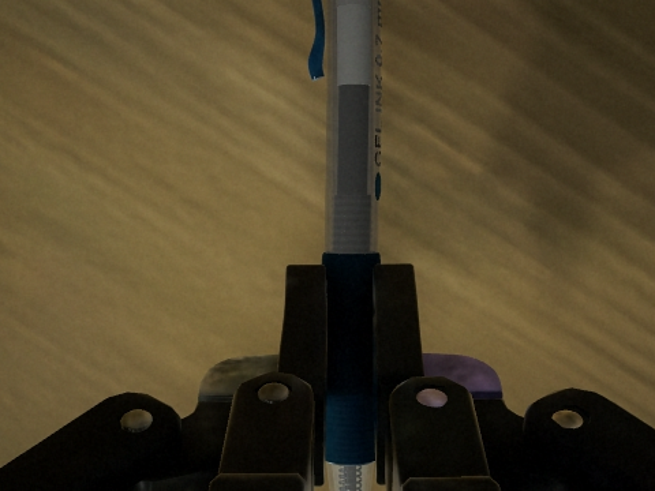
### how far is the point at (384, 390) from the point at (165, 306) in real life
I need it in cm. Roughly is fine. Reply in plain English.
I'd say 10 cm.

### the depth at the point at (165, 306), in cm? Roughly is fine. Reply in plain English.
Roughly 24 cm from the viewpoint.

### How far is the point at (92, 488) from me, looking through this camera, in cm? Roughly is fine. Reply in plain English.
14 cm from the camera.

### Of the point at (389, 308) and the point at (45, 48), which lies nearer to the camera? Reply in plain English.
The point at (389, 308) is the nearer one.

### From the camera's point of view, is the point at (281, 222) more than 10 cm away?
Yep

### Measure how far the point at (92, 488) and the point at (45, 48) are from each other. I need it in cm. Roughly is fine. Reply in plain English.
About 13 cm.

